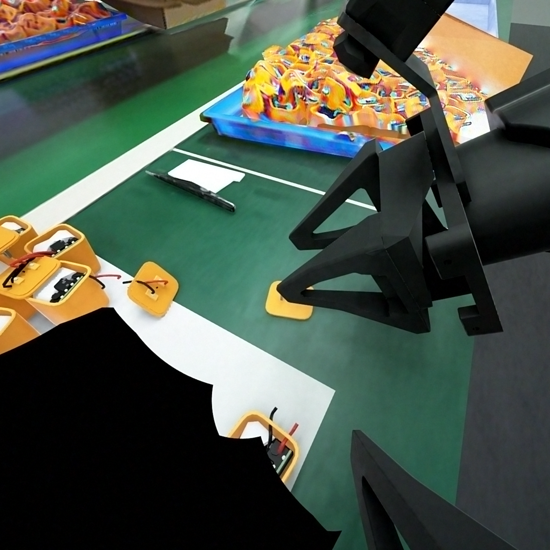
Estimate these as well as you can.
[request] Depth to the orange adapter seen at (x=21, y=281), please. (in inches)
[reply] 7.6 in
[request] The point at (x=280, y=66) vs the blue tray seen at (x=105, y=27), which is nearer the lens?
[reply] the point at (x=280, y=66)
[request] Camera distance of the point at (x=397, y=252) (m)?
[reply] 0.117 m
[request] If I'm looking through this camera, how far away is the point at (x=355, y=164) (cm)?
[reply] 17.0 cm
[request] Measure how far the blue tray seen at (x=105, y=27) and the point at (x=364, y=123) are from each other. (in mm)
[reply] 696 mm
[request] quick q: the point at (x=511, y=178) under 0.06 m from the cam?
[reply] no
